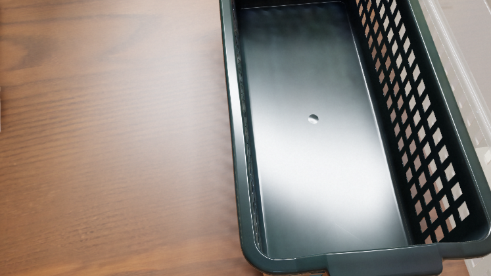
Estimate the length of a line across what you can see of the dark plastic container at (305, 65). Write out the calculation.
True span ≈ 12.8 cm
Edges: (226, 93), (446, 75)
Span in pixels = √((446 - 226)² + (93 - 75)²) = 221 px
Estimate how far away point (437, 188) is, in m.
0.340
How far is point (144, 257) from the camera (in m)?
0.316
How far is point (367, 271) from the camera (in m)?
0.214
